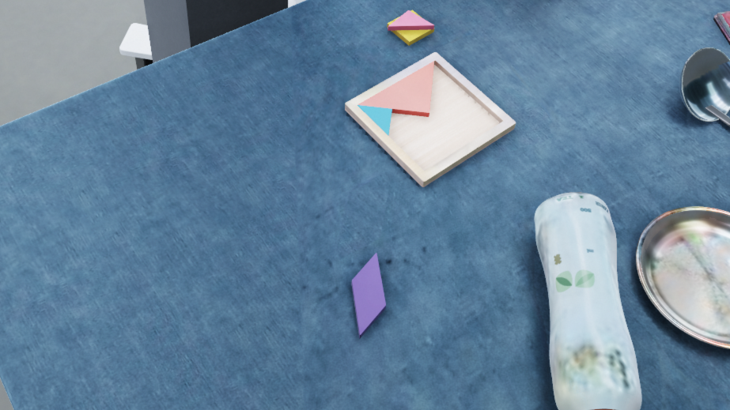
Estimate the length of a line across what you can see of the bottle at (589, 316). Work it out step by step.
Actual span ≈ 5.5 cm
Opposite edges: (550, 323), (623, 311)
Apparent span = √((623 - 550)² + (323 - 311)²) = 74 px
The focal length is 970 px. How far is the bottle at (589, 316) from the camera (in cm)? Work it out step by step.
Depth = focal length · actual span / apparent span = 970 · 5.5 / 74 = 72.1 cm
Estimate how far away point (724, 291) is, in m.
0.814
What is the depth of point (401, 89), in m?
0.946
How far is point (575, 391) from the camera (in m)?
0.698
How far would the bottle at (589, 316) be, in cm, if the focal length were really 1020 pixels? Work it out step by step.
Depth = focal length · actual span / apparent span = 1020 · 5.5 / 74 = 75.8 cm
